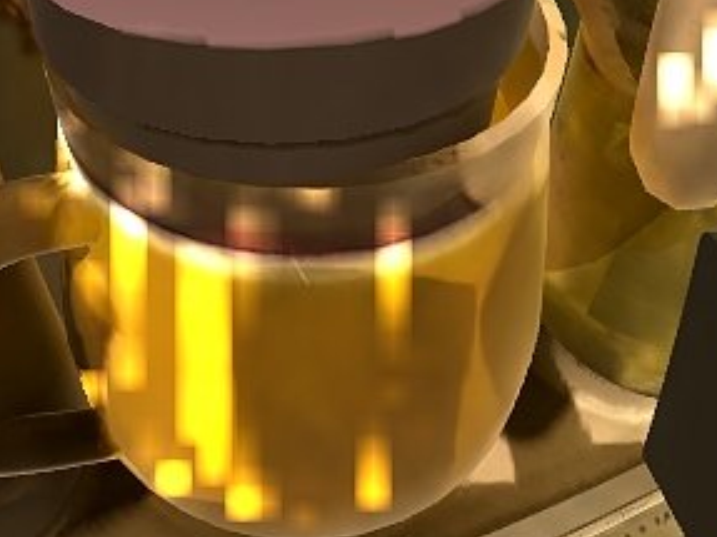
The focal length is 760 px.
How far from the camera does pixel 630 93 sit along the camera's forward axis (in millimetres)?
126

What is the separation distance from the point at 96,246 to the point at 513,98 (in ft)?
0.217

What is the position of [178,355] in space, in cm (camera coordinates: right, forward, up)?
(-2.4, 9.9, -1.2)

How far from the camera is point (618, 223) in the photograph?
0.143 metres

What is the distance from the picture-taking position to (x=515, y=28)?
0.245ft

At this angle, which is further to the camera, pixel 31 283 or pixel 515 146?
pixel 31 283

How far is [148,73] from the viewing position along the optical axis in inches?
2.56

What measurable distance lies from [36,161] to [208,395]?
3.72 inches

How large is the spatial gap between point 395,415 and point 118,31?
0.222 ft

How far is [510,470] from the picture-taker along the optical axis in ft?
0.533

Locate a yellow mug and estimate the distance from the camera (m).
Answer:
[233, 415], 0.104 m

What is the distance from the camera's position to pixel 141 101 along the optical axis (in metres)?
0.068

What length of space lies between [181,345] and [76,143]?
1.17 inches

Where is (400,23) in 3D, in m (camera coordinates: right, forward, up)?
(0.004, 0.063, 0.021)

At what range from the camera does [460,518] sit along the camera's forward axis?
6.11 inches

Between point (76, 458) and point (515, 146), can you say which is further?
point (76, 458)

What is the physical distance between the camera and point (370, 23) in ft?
0.206
